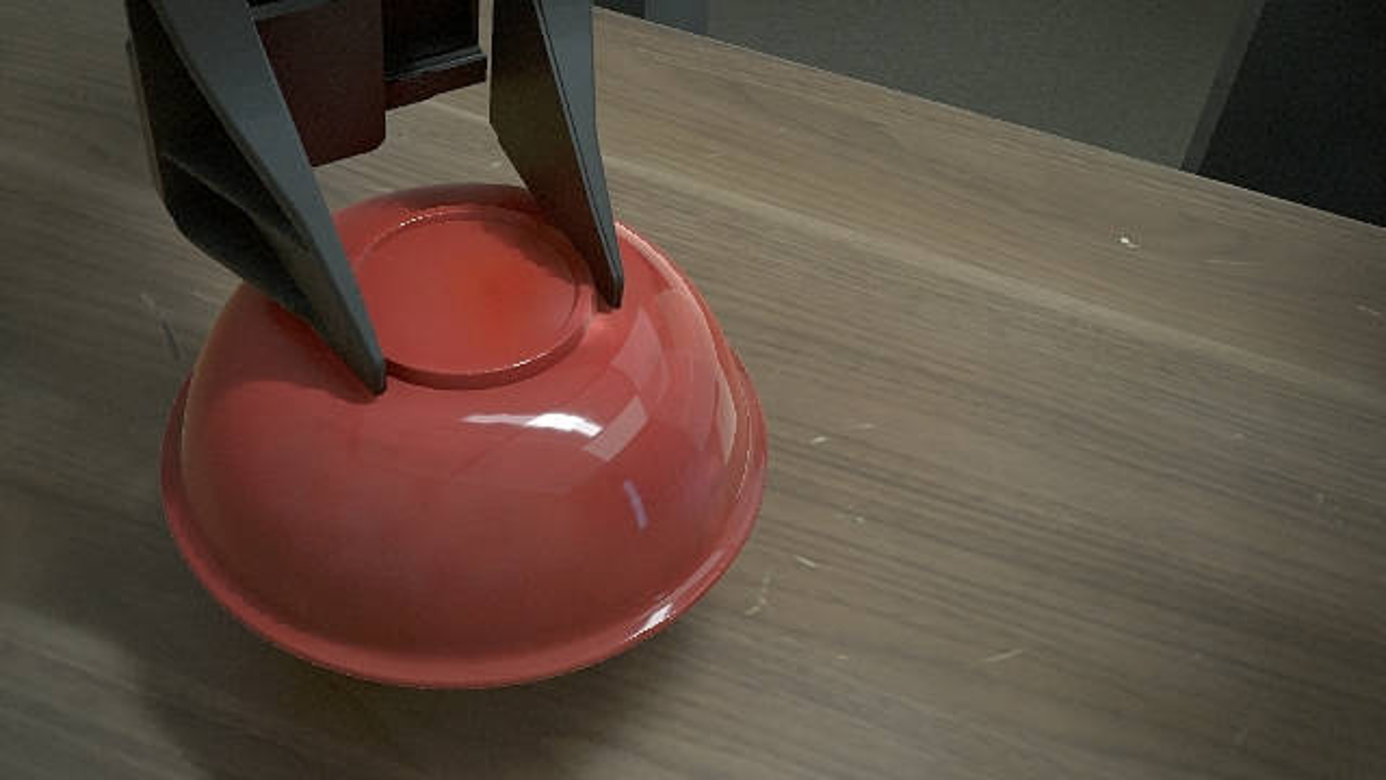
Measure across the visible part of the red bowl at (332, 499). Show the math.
Real size ≈ 14.1 cm
Edge pixels: (238, 621), (685, 275)
Apparent size = √((685 − 238)² + (621 − 275)²) = 565 px
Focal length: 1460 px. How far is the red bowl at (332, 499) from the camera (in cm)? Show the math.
Distance = focal length × real size / apparent size = 1460 × 14.1 / 565 = 36.4 cm
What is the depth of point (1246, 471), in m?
0.492
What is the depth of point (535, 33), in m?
0.354
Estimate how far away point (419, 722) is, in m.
0.392
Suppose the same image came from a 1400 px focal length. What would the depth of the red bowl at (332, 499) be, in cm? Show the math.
Distance = focal length × real size / apparent size = 1400 × 14.1 / 565 = 34.9 cm
